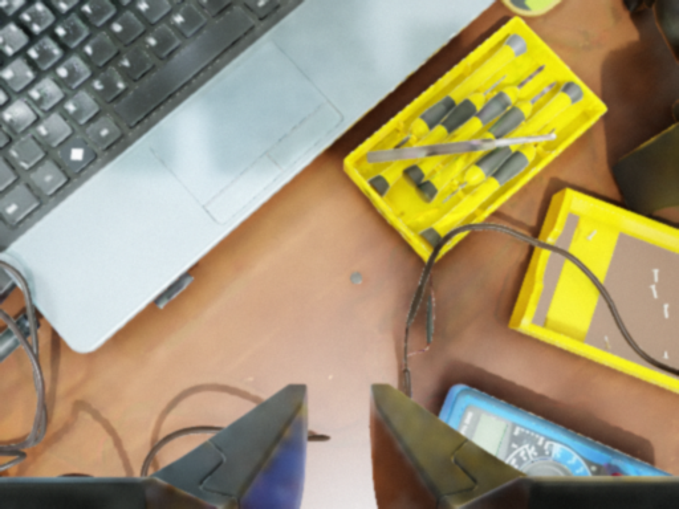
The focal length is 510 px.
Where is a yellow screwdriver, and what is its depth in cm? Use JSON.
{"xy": [491, 113], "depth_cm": 29.4}
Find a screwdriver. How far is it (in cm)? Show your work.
Position in the image: (458, 165)
Edges: (419, 198), (466, 152)
Size in pixels = √((466 − 419)² + (198 − 152)²) = 66 px
Real size ≈ 3.8 cm
Depth = focal length × real size / size in pixels = 510 × 3.8 / 66 = 29.4 cm
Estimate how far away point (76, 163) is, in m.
0.277
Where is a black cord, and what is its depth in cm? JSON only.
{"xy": [415, 304], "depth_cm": 26.7}
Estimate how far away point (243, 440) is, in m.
0.076
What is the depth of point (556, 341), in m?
0.274
